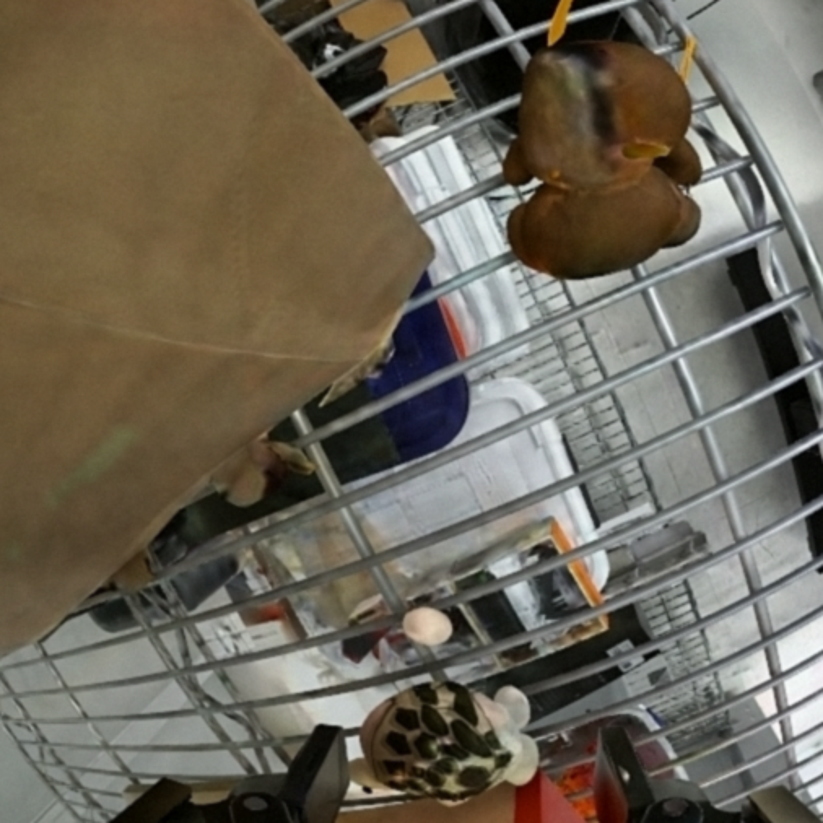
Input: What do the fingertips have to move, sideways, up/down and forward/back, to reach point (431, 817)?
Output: Shift 1.4 cm to the left, 4.0 cm down and 1.0 cm forward.
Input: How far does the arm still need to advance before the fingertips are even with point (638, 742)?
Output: Something like 1.9 cm.
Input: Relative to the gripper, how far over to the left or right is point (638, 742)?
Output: I'd say 5.6 cm to the right.
